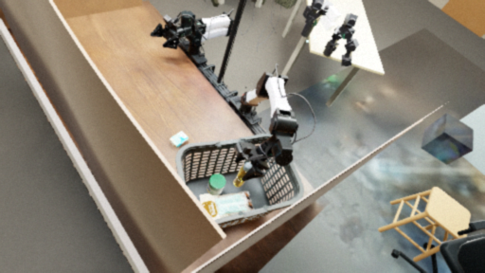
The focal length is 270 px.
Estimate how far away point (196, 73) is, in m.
1.564
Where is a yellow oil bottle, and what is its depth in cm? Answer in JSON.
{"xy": [236, 183], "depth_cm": 116.3}
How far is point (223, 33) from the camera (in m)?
1.603
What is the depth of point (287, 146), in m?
0.838
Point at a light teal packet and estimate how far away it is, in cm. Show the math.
Pixel: (236, 204)
Edges: (217, 207), (244, 201)
Apparent size = √((244 - 217)² + (207 - 201)²) = 28 px
Physical size ≈ 11.8 cm
Distance = focal length × physical size / apparent size = 270 × 11.8 / 28 = 113.8 cm
